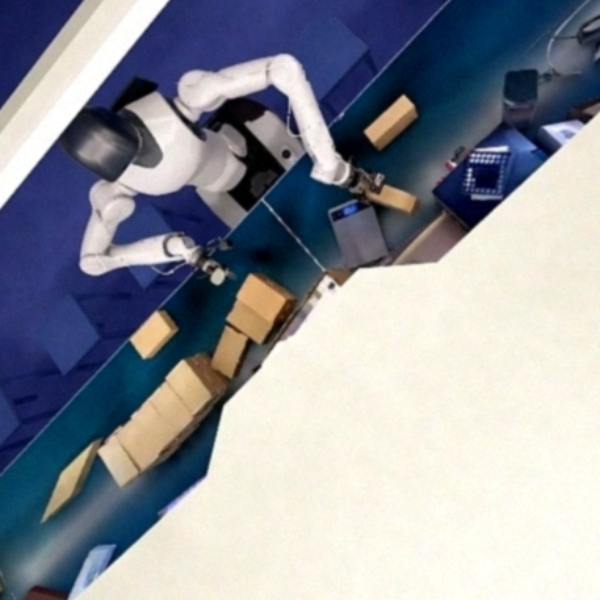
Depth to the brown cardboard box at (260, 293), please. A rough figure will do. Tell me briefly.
The camera sees the brown cardboard box at (260, 293) at a depth of 6ft.
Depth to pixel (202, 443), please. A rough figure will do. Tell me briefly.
The camera sees pixel (202, 443) at a depth of 7ft.
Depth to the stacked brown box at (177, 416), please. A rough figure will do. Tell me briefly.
The camera sees the stacked brown box at (177, 416) at a depth of 6ft.
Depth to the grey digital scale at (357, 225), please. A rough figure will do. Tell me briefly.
The camera sees the grey digital scale at (357, 225) at a depth of 6ft.
